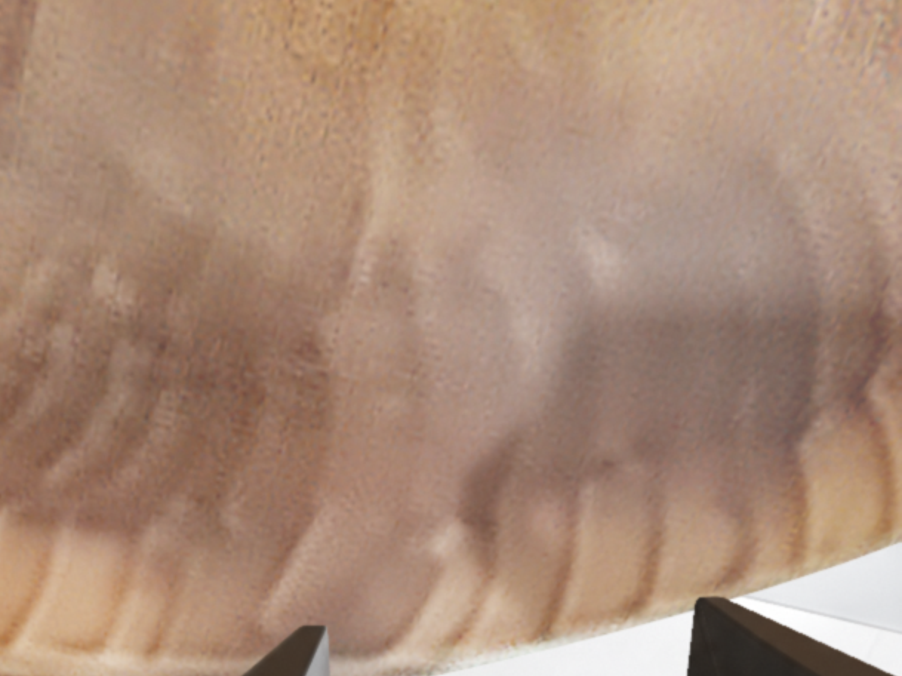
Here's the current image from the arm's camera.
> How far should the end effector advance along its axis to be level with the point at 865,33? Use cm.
3.5 cm
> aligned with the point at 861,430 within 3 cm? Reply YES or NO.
NO
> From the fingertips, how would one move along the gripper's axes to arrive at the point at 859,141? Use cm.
right by 4.7 cm, then up by 5.3 cm, then forward by 3.6 cm
